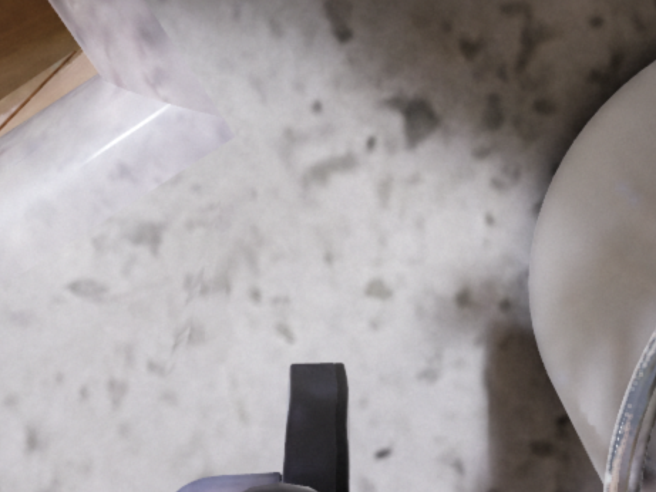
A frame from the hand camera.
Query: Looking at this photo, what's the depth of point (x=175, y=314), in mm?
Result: Depth: 227 mm.
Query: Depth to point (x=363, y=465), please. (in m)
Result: That's 0.238 m.
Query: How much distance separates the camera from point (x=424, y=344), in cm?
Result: Depth: 23.0 cm.
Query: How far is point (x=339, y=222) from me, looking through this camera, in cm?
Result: About 22.2 cm from the camera.
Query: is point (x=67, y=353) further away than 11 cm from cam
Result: Yes
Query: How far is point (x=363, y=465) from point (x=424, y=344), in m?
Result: Estimated: 0.027 m.
